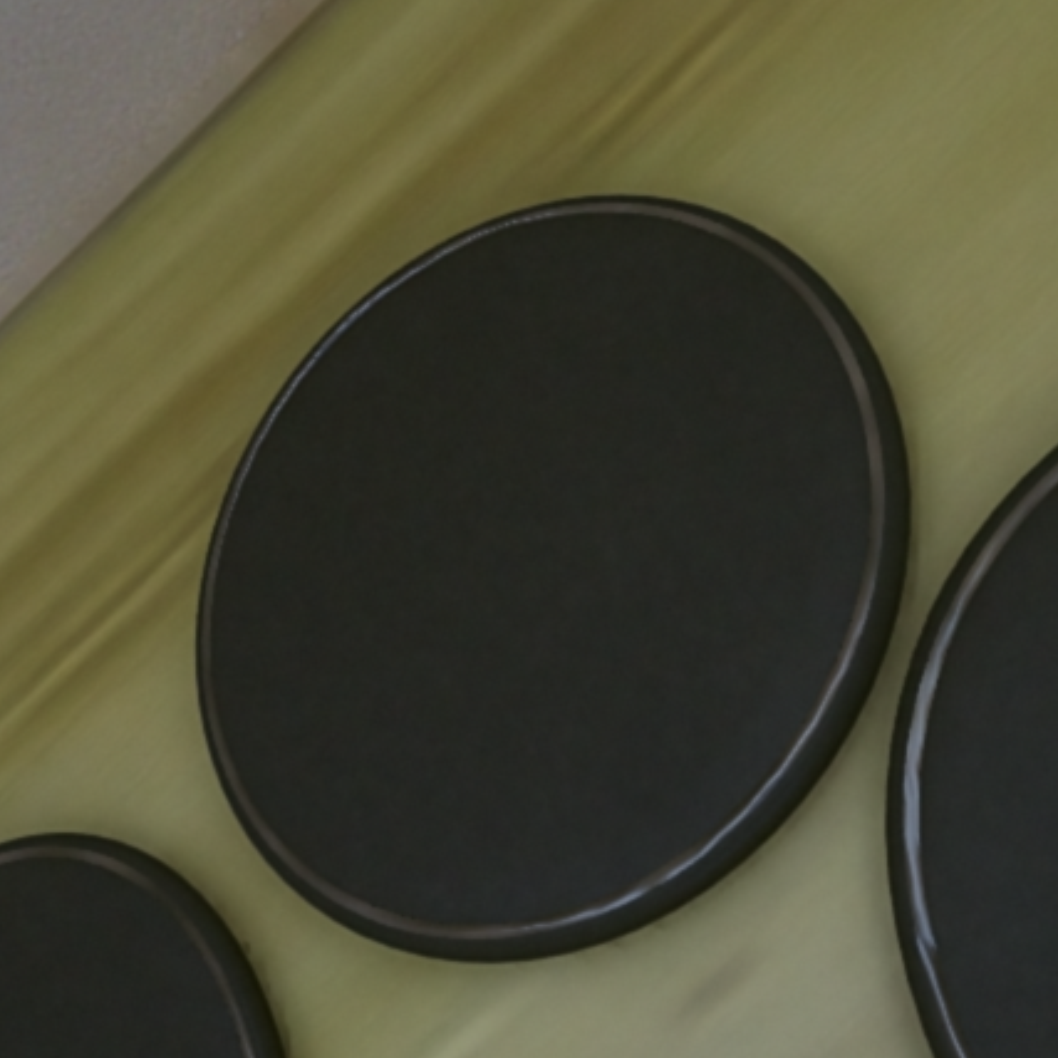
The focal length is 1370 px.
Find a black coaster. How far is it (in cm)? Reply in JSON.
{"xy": [434, 732], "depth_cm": 18.1}
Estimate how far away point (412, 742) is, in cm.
18.2
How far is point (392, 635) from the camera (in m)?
0.192
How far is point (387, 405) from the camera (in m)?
0.214
